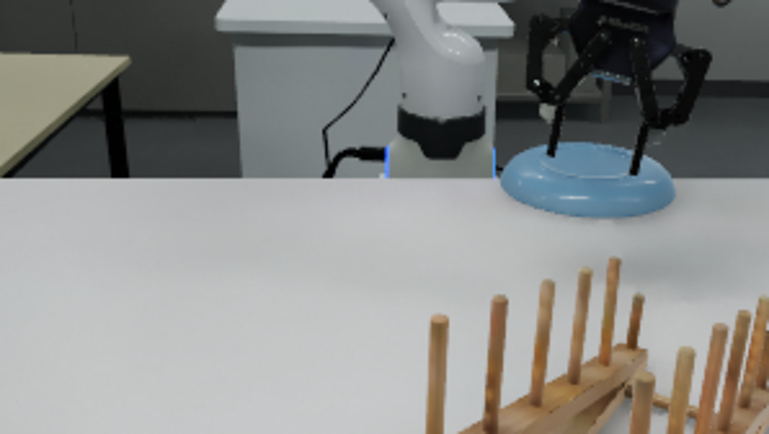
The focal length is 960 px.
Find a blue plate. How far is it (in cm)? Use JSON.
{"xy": [599, 184], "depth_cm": 101.2}
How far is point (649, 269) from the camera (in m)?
0.89
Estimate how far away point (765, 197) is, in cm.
108.6
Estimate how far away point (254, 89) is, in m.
1.98
